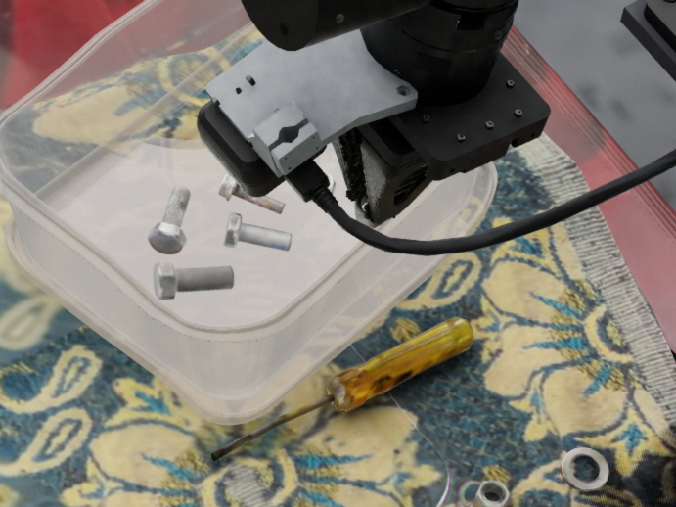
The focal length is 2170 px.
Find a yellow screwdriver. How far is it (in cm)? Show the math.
Position in the image: (444, 345)
Edges: (211, 458), (472, 328)
Span in the image = √((472 - 211)² + (458 - 328)²) = 292 px
Real span ≈ 14.8 cm
Distance = focal length · real span / span in the image = 2170 · 14.8 / 292 = 110.0 cm
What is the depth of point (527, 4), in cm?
226.8
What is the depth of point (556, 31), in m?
2.254
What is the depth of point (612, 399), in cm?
110.0
